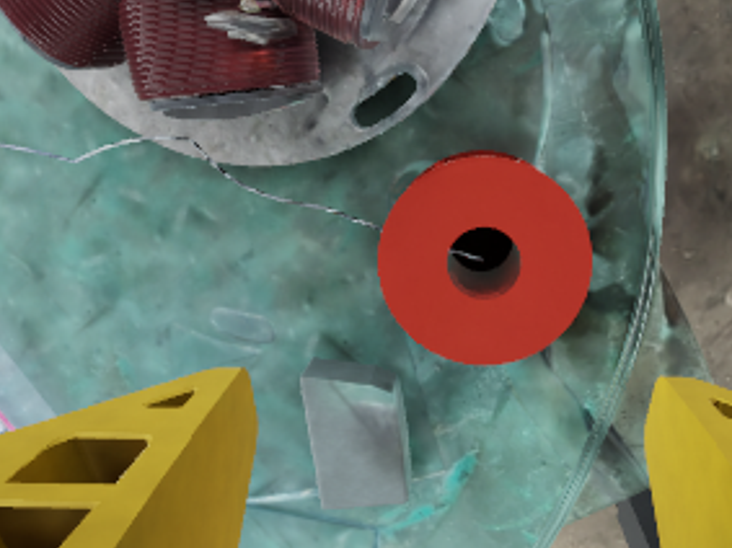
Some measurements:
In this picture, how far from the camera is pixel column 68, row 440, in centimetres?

About 7.8 centimetres.

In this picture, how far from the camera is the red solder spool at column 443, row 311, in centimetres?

About 14.2 centimetres.

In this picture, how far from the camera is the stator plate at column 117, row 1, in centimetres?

About 12.6 centimetres.

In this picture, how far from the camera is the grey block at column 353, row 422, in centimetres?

About 16.4 centimetres.

